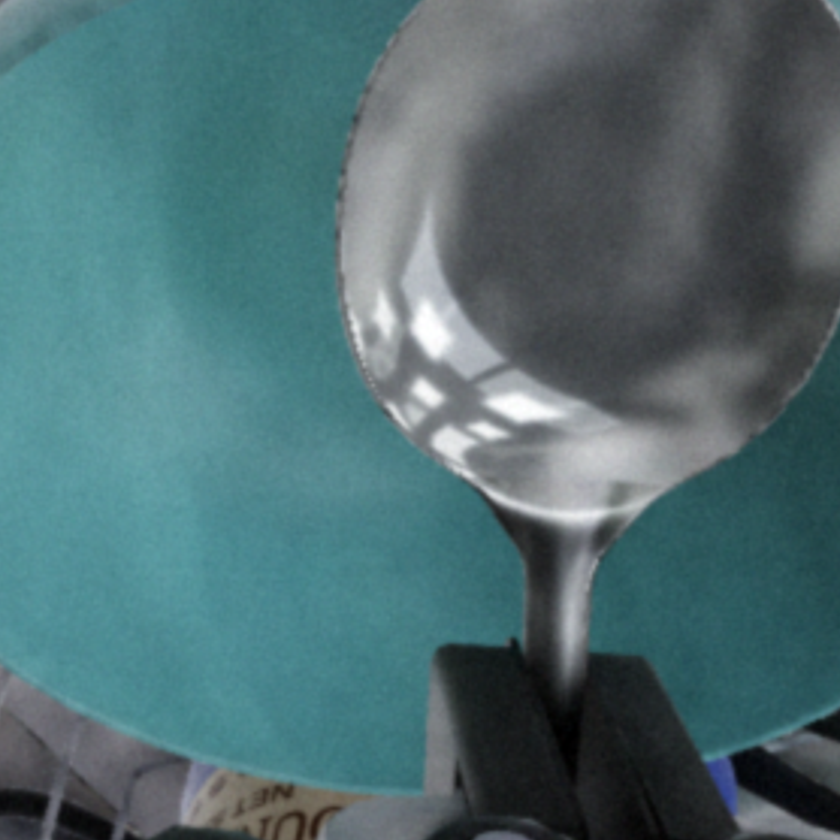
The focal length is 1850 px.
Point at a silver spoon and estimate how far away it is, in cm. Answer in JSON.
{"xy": [633, 104], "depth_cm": 14.9}
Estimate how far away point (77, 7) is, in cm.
21.1
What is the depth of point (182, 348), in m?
0.332
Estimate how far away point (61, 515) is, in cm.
31.9
